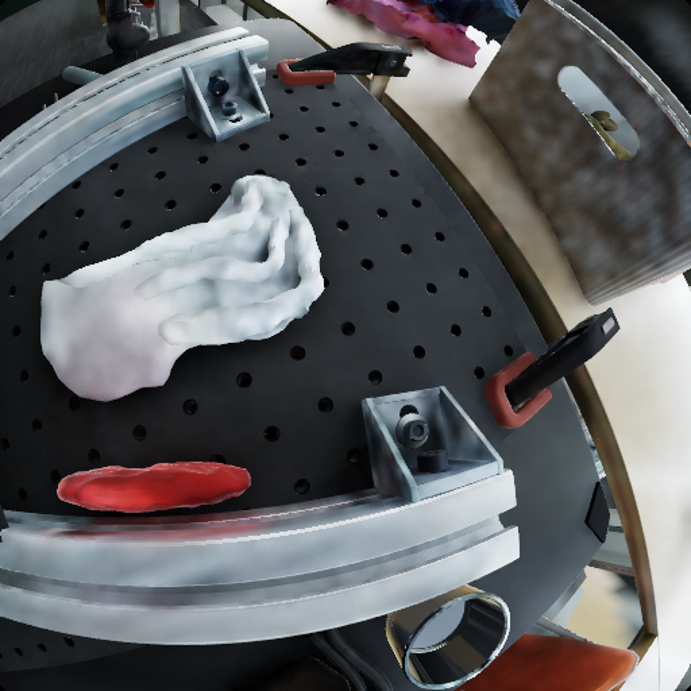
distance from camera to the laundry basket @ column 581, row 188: 21 centimetres
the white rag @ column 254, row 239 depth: 14 centimetres
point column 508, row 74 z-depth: 22 centimetres
